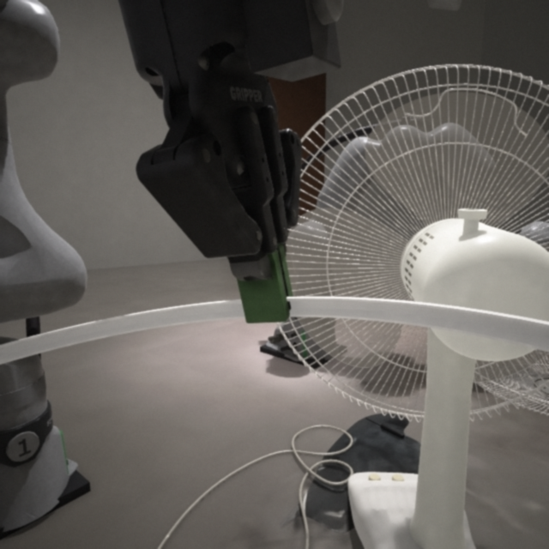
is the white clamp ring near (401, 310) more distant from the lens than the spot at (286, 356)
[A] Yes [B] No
B
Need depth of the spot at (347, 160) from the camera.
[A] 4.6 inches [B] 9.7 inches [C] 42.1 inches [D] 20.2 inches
C
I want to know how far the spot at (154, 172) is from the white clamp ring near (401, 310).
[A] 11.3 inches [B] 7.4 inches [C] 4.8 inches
C
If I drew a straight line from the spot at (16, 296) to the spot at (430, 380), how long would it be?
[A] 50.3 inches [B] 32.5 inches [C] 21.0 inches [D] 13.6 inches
C
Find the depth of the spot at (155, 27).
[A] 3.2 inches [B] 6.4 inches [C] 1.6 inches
B
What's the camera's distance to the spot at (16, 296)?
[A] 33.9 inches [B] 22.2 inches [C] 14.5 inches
B
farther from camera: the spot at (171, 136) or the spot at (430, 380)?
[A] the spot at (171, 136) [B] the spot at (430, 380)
B
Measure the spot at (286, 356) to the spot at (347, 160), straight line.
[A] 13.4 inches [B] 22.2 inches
B
